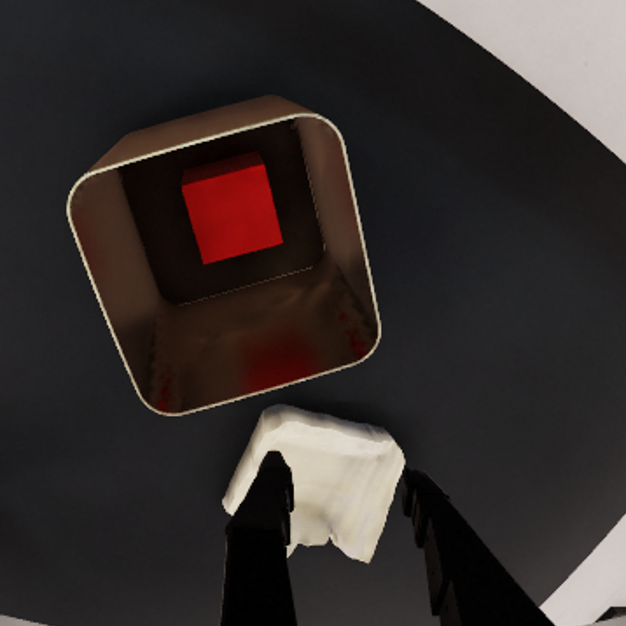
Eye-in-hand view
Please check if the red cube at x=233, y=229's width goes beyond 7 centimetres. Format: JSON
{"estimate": false}
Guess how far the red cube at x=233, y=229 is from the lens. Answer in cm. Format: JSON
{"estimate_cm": 19.5}
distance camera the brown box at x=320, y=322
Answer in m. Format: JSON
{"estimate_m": 0.193}
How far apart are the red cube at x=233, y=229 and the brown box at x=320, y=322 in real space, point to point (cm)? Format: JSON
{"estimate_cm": 4.4}
